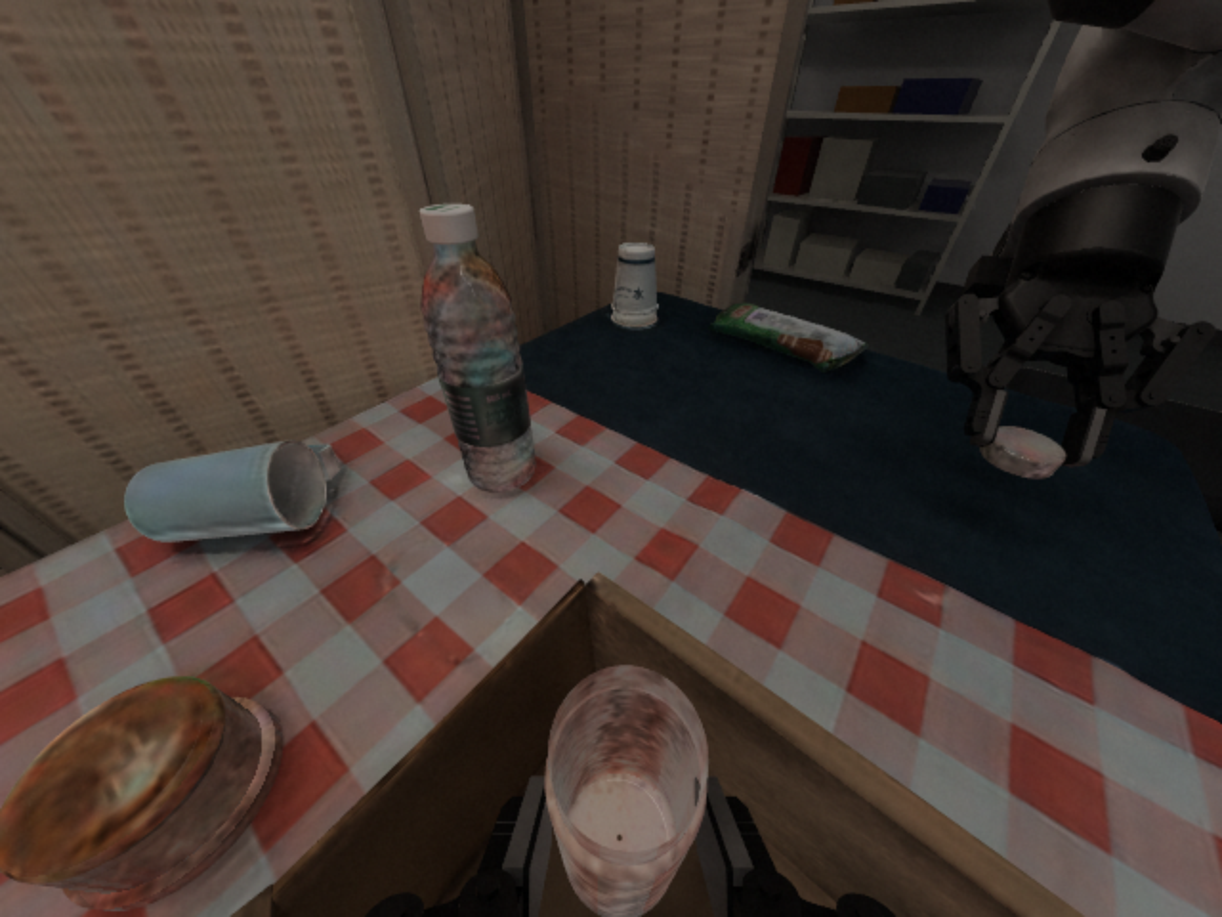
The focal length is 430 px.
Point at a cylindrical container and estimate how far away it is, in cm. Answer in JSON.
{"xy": [592, 776], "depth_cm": 18.7}
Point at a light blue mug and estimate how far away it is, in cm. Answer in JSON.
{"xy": [182, 511], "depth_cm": 30.4}
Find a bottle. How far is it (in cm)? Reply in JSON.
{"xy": [478, 417], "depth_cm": 32.5}
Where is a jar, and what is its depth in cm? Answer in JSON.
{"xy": [235, 809], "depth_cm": 20.7}
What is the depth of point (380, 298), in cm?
50.7
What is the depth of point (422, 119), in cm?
45.8
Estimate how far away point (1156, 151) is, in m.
0.25
